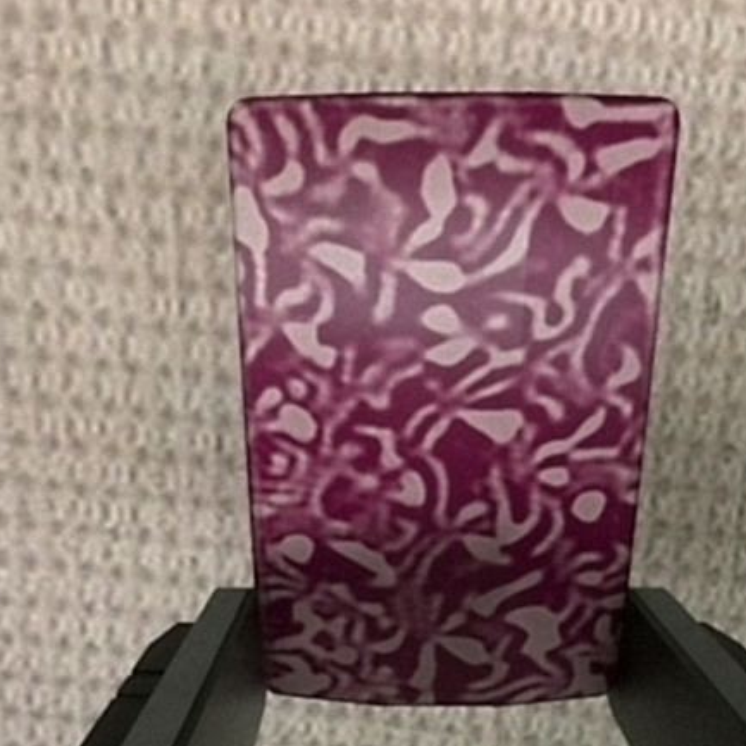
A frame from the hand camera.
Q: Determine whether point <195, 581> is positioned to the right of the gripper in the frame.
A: No
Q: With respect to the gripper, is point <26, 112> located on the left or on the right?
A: left
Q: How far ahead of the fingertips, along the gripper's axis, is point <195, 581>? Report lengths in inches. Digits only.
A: 2.4
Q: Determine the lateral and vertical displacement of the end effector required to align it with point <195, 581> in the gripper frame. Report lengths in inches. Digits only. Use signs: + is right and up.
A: (-2.4, -0.9)
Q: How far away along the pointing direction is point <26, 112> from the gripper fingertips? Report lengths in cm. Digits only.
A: 6.1
